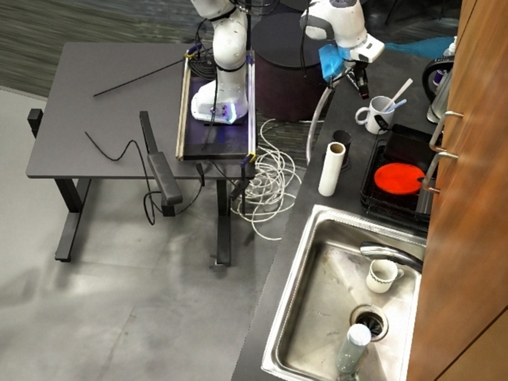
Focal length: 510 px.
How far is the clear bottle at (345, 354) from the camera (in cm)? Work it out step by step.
Actual span ≈ 5.5 cm
Endpoints: (339, 351), (357, 361)
Span in pixels = √((357 − 339)² + (361 − 351)²) = 21 px
Depth = focal length × actual span ÷ span in pixels = 510 × 5.5 ÷ 21 = 133.6 cm
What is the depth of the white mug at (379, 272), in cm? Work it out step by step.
Actual span ≈ 8.1 cm
Endpoints: (371, 264), (391, 284)
Span in pixels = √((391 − 371)² + (284 − 264)²) = 28 px
Depth = focal length × actual span ÷ span in pixels = 510 × 8.1 ÷ 28 = 147.5 cm
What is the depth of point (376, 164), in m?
1.689
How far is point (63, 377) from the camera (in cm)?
210.8
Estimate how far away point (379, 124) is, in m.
1.762
